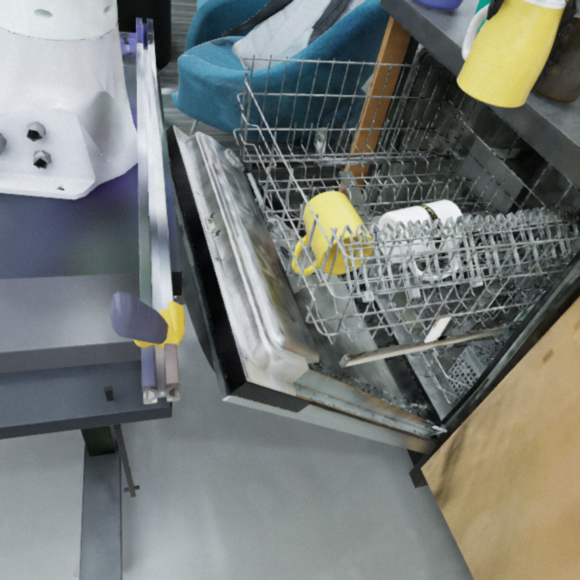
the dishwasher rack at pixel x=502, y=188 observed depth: 91.6 cm.
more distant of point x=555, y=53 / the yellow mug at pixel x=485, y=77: Point x=555, y=53.
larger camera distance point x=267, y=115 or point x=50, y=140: Point x=267, y=115.
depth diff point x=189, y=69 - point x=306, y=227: 58.0 cm.
